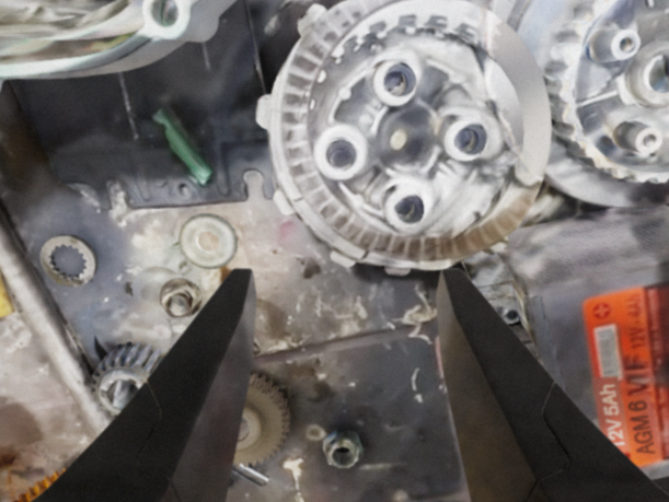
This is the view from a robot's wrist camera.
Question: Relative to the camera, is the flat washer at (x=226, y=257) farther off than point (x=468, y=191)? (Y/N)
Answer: Y.

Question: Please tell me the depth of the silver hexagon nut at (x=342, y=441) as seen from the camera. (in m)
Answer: Around 0.312 meters.

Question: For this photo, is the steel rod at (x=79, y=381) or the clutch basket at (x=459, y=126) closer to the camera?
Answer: The clutch basket.

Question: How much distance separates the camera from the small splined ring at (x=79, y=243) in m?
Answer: Around 0.279 meters.

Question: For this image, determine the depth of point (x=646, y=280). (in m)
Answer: Around 0.211 meters.

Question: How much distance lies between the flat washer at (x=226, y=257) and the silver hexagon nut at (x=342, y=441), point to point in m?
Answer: Around 0.122 meters.

